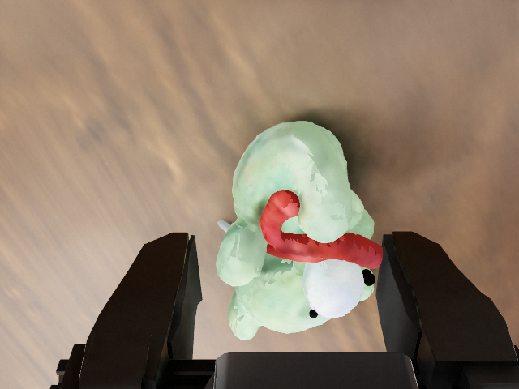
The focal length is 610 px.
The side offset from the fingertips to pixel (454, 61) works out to 4 cm to the right.
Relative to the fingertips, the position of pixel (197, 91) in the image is higher.
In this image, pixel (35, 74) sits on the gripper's left.
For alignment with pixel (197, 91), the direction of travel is left.
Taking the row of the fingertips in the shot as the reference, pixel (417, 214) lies above it.
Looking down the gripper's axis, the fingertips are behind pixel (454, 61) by 2 cm.
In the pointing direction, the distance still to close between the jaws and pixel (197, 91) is 2 cm.
